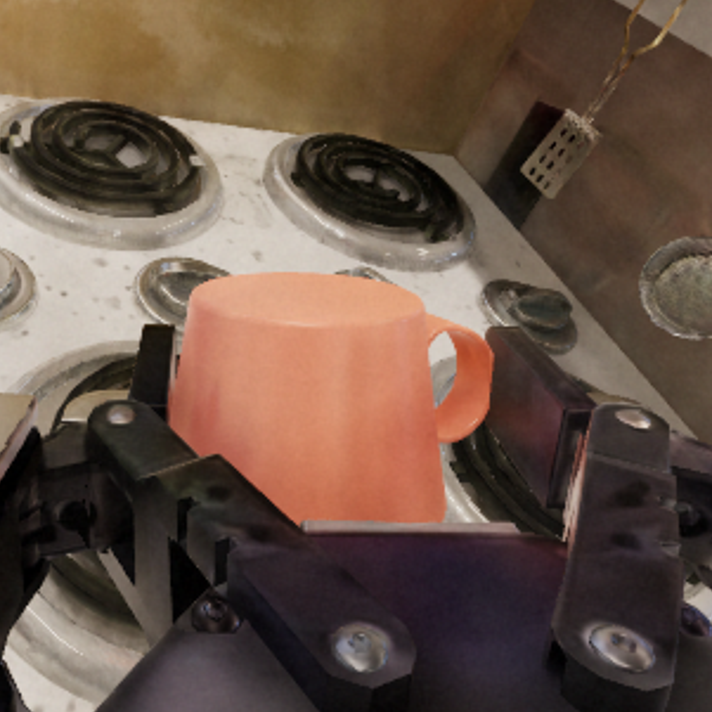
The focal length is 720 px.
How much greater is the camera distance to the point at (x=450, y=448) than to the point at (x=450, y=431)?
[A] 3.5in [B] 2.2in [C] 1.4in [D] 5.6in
D

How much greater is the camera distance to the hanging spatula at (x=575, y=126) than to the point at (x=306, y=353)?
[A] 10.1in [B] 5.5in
A

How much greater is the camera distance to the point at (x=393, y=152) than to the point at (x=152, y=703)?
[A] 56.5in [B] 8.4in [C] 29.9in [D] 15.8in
D

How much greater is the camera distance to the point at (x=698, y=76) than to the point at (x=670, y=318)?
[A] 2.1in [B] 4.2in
A

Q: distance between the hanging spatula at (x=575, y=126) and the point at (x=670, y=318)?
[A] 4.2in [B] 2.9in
A

